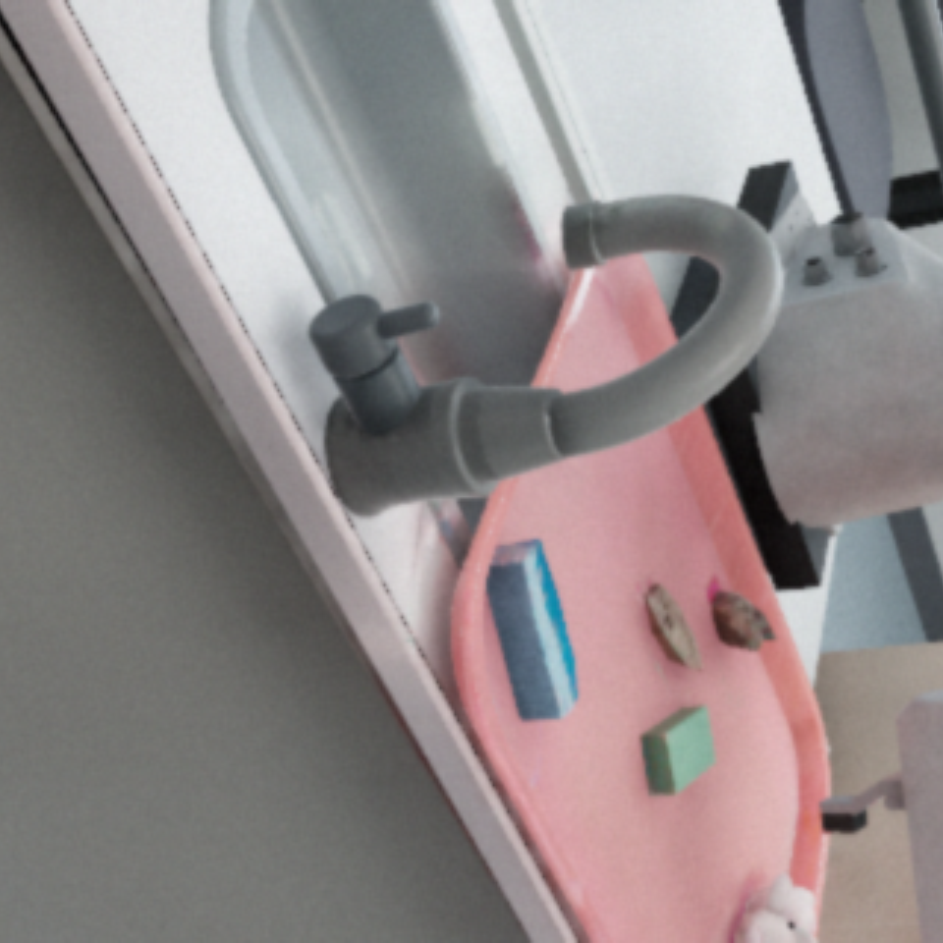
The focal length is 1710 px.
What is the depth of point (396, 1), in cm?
69.0
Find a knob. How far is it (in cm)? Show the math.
Pixel: (340, 325)
Edges: (359, 295), (390, 356)
Size in the image = sqrt((390 - 359)^2 + (356 - 295)^2) = 68 px
Physical size: about 2.3 cm
Depth = focal length * physical size / size in the image = 1710 * 2.3 / 68 = 57.8 cm
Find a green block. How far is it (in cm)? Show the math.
Pixel: (673, 761)
Edges: (672, 713), (683, 786)
Size in the image = sqrt((683 - 672)^2 + (786 - 713)^2) = 74 px
Physical size: about 3.6 cm
Depth = focal length * physical size / size in the image = 1710 * 3.6 / 74 = 83.2 cm
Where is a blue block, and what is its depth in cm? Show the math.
Pixel: (520, 599)
Edges: (509, 545), (555, 718)
Size in the image = sqrt((555 - 509)^2 + (718 - 545)^2) = 179 px
Physical size: about 7.0 cm
Depth = focal length * physical size / size in the image = 1710 * 7.0 / 179 = 66.9 cm
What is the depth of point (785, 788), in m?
0.980
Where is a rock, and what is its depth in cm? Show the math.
Pixel: (732, 611)
Edges: (720, 589), (755, 650)
Size in the image = sqrt((755 - 720)^2 + (650 - 589)^2) = 70 px
Physical size: about 3.7 cm
Depth = focal length * physical size / size in the image = 1710 * 3.7 / 70 = 90.4 cm
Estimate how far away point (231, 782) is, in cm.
67.7
